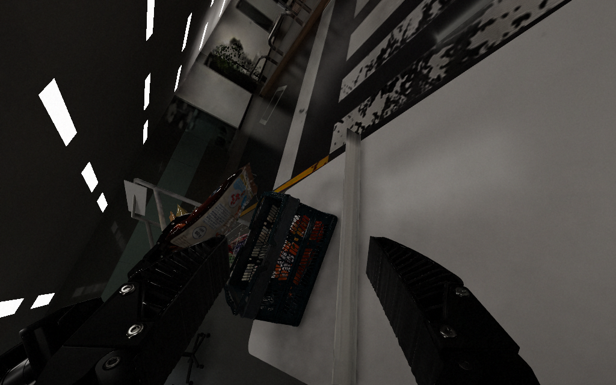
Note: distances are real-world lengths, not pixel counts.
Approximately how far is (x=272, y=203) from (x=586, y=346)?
66.9 centimetres

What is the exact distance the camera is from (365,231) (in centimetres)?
55.7

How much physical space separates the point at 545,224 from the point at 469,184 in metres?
0.114

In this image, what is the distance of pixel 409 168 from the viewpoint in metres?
0.519

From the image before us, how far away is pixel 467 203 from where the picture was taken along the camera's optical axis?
1.273 ft

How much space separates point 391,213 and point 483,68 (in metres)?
0.316

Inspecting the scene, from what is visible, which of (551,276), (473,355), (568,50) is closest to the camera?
(473,355)

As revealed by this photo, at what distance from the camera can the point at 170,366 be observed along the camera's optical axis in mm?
92

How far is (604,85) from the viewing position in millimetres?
302

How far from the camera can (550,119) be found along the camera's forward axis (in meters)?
0.336

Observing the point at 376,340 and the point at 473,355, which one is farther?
the point at 376,340

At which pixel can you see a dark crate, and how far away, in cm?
(299, 300), 65.9 cm

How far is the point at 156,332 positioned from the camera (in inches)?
3.30

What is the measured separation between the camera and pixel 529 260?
0.976 feet

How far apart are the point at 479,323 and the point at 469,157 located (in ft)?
1.326

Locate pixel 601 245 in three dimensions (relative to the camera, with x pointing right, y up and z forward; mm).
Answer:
(301, -54, 254)

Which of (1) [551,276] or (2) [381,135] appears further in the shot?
(2) [381,135]

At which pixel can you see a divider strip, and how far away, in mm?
(348, 255), 540 mm

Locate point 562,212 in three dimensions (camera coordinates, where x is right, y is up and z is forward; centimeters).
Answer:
(29.6, -2.3, 28.9)

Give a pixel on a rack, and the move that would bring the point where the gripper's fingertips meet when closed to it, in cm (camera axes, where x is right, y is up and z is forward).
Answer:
[133, 199], offset (-98.9, -0.7, 125.4)
